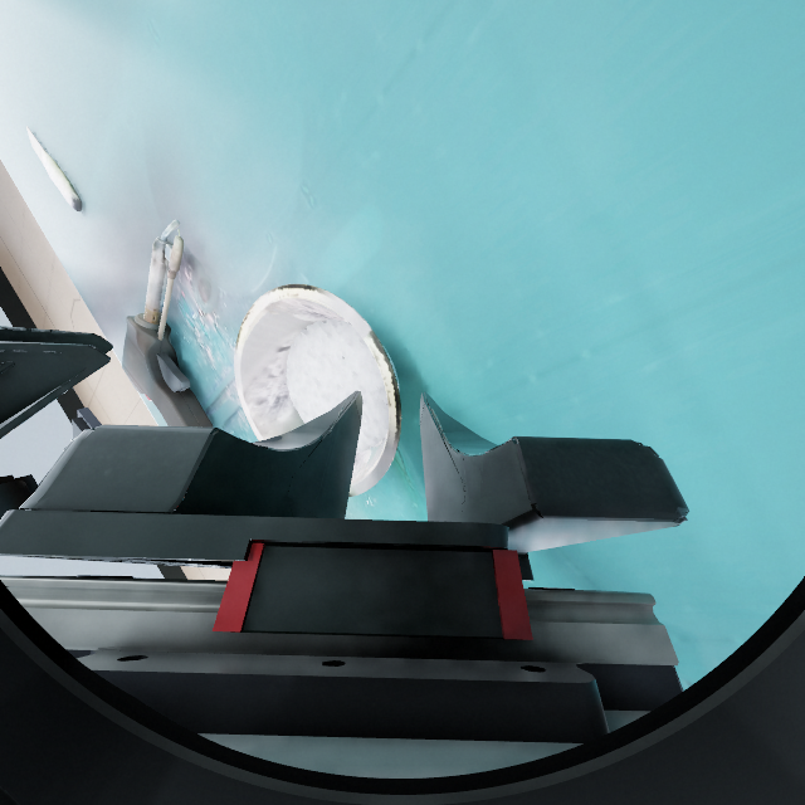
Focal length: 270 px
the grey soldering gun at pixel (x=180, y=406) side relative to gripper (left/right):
left
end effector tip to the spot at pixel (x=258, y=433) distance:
126 mm
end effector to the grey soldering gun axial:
57 mm
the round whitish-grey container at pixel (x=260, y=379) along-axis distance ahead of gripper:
41 mm
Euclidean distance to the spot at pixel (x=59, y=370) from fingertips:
194 mm
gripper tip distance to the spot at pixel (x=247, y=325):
111 mm
